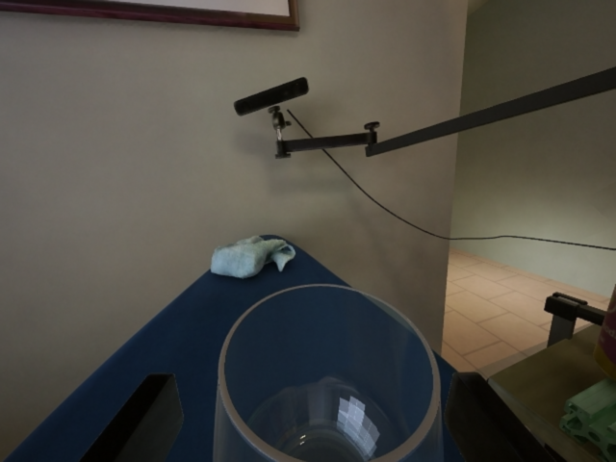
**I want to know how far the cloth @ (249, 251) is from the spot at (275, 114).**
32.1 cm

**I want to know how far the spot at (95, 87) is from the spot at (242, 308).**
59.9 cm

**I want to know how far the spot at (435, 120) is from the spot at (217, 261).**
79.8 cm

